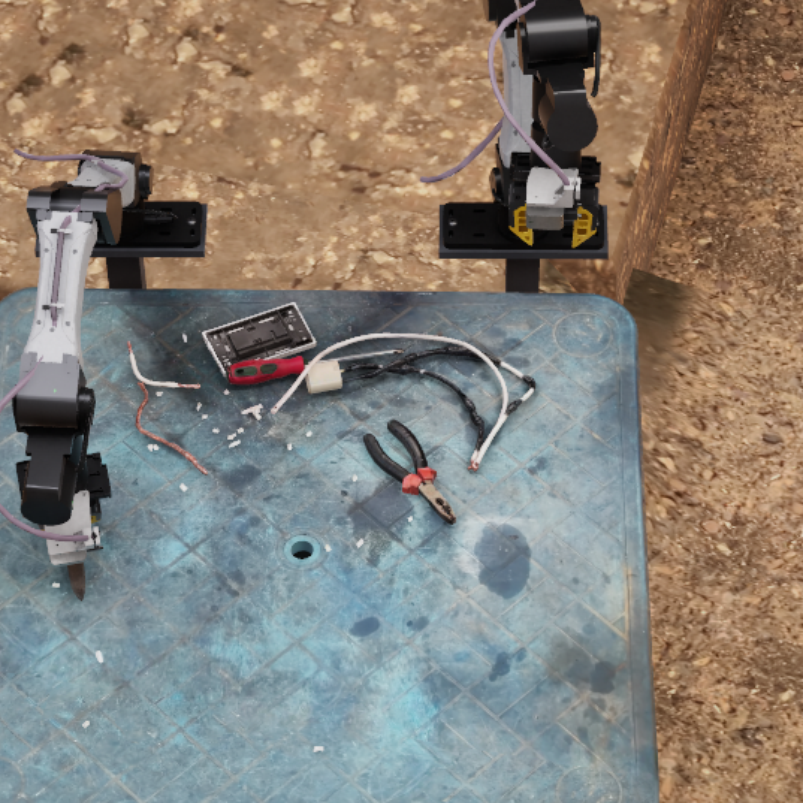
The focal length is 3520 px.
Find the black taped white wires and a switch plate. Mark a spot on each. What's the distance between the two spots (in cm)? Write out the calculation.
Black taped white wires: pixel (465, 400), depth: about 420.6 cm
Switch plate: pixel (275, 325), depth: about 427.4 cm
Difference in the image plane: about 24.7 cm
Depth difference = 427.4 - 420.6 = 6.8 cm
Distance = sqrt(difference in the image plane^2 + depth difference^2) = sqrt(24.7^2 + 6.8^2) = 25.6 cm
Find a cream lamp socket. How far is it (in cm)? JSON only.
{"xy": [317, 382], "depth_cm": 420.0}
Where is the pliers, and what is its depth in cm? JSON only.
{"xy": [413, 488], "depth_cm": 411.3}
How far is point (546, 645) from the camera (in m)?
3.98
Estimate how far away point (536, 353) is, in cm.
426.4
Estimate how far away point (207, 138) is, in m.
5.10
